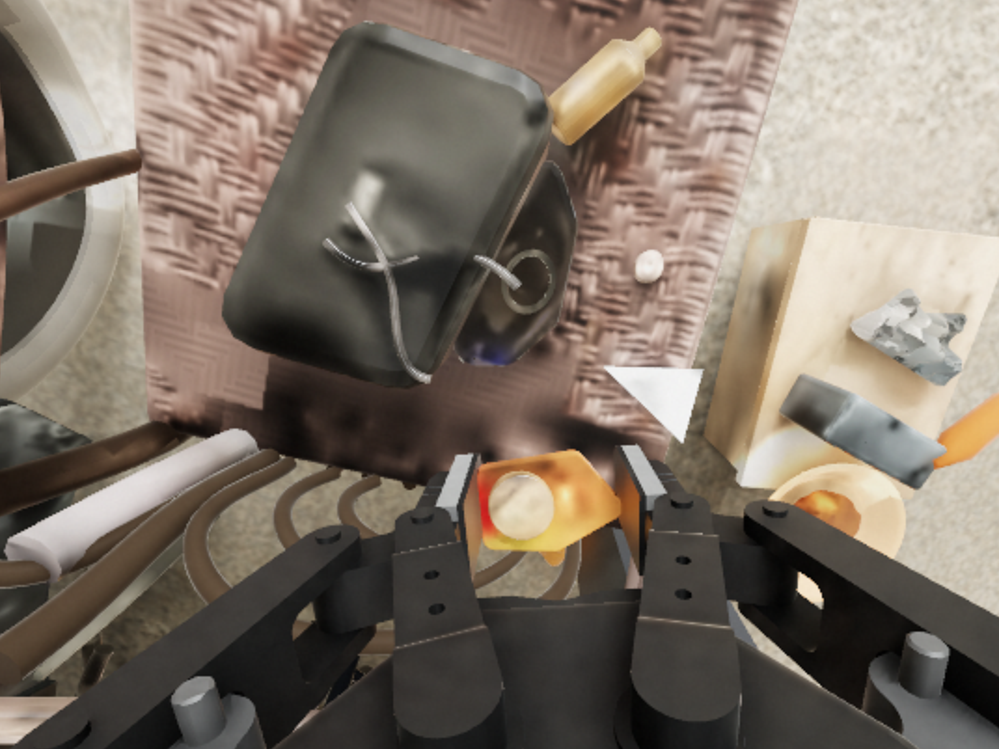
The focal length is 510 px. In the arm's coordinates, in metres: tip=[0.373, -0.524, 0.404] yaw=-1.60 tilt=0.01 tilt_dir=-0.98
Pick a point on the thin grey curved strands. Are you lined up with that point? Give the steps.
Thin grey curved strands: pixel (392, 285)
Where the gripper would land: (537, 339)
Offset right in the image ≈ -0.098 m
Offset up in the image ≈ 0.054 m
Image right, in the arm's axes = (cos(yaw), sin(yaw)) = (cos(-1.60), sin(-1.60)) = (-0.029, -1.000)
Image up, in the arm's axes = (-sin(yaw), cos(yaw)) = (1.000, -0.029)
Move = offset right * image right + offset up * image up = -0.098 * (-0.029, -1.000) + 0.054 * (1.000, -0.029) = (0.057, 0.096) m
Goal = tip + move = (0.373, -0.524) + (0.057, 0.096) = (0.430, -0.428) m
Length of the move = sqrt(0.057^2 + 0.096^2) = 0.112 m
Lined up (within 0.02 m)? 0.112 >= 0.02, so no
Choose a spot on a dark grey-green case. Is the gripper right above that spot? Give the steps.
Dark grey-green case: pixel (451, 176)
Where the gripper would land: (537, 339)
Offset right in the image ≈ -0.050 m
Offset up in the image ≈ 0.121 m
Image right, in the arm's axes = (cos(yaw), sin(yaw)) = (cos(-1.60), sin(-1.60)) = (-0.029, -1.000)
Image up, in the arm's axes = (-sin(yaw), cos(yaw)) = (1.000, -0.029)
Move = offset right * image right + offset up * image up = -0.050 * (-0.029, -1.000) + 0.121 * (1.000, -0.029) = (0.122, 0.046) m
Goal = tip + move = (0.373, -0.524) + (0.122, 0.046) = (0.495, -0.478) m
Length of the move = sqrt(0.122^2 + 0.046^2) = 0.130 m
Lined up (within 0.02 m)? 0.130 >= 0.02, so no
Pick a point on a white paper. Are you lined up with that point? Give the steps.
White paper: pixel (679, 384)
Where the gripper would land: (537, 339)
Offset right in the image ≈ 0.125 m
Offset up in the image ≈ -0.045 m
Image right, in the arm's axes = (cos(yaw), sin(yaw)) = (cos(-1.60), sin(-1.60)) = (-0.029, -1.000)
Image up, in the arm's axes = (-sin(yaw), cos(yaw)) = (1.000, -0.029)
Move = offset right * image right + offset up * image up = 0.125 * (-0.029, -1.000) + (-0.045) * (1.000, -0.029) = (-0.049, -0.124) m
Goal = tip + move = (0.373, -0.524) + (-0.049, -0.124) = (0.324, -0.648) m
Length of the move = sqrt((-0.049)^2 + (-0.124)^2) = 0.133 m
Lined up (within 0.02 m)? 0.133 >= 0.02, so no
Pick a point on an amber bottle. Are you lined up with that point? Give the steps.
Amber bottle: pixel (602, 82)
Where the gripper would land: (537, 339)
Offset right in the image ≈ 0.056 m
Offset up in the image ≈ 0.183 m
Image right, in the arm's axes = (cos(yaw), sin(yaw)) = (cos(-1.60), sin(-1.60)) = (-0.029, -1.000)
Image up, in the arm's axes = (-sin(yaw), cos(yaw)) = (1.000, -0.029)
Move = offset right * image right + offset up * image up = 0.056 * (-0.029, -1.000) + 0.183 * (1.000, -0.029) = (0.181, -0.061) m
Goal = tip + move = (0.373, -0.524) + (0.181, -0.061) = (0.554, -0.585) m
Length of the move = sqrt(0.181^2 + (-0.061)^2) = 0.191 m
Lined up (within 0.02 m)? 0.191 >= 0.02, so no
